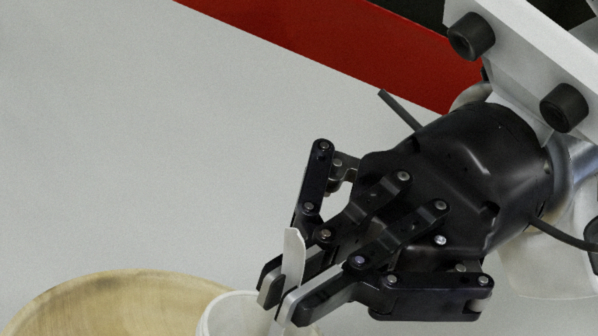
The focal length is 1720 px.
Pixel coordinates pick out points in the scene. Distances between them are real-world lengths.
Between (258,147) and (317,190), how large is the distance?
0.421 meters

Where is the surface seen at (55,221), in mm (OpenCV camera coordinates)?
(-155, 34, 1095)

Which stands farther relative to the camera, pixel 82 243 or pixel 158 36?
pixel 158 36

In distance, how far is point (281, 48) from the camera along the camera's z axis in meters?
1.437

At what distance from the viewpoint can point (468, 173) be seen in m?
0.881

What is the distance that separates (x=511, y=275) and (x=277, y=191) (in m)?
0.313

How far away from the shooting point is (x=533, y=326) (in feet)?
4.141

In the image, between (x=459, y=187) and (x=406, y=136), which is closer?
(x=459, y=187)

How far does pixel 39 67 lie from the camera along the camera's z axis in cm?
123.6

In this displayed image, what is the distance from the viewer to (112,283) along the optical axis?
38.87 inches

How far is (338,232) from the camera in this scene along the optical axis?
0.851m

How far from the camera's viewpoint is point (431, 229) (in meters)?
0.863

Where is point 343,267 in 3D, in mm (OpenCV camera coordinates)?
(22, 49, 842)

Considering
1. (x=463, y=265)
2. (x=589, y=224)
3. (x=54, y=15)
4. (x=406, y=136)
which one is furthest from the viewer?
(x=406, y=136)

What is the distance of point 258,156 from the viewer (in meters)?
1.277

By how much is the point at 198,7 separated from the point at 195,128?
0.963 feet

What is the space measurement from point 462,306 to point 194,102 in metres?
0.489
